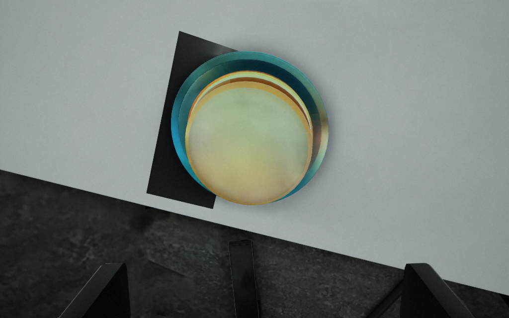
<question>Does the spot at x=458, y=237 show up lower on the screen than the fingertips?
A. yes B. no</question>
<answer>B</answer>
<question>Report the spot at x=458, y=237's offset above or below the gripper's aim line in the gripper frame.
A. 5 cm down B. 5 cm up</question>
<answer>A</answer>
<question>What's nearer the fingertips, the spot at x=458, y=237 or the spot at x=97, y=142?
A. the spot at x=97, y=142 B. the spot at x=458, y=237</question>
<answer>A</answer>
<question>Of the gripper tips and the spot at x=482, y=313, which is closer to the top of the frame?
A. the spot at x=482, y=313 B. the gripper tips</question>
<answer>B</answer>
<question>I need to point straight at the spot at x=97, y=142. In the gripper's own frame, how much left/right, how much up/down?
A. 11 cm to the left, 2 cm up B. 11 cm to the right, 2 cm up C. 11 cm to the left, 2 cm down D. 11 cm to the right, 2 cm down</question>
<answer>A</answer>
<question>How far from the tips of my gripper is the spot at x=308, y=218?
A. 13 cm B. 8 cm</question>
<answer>A</answer>
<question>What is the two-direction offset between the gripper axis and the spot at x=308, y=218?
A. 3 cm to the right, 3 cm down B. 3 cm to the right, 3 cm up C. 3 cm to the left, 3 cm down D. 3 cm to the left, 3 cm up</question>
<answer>A</answer>
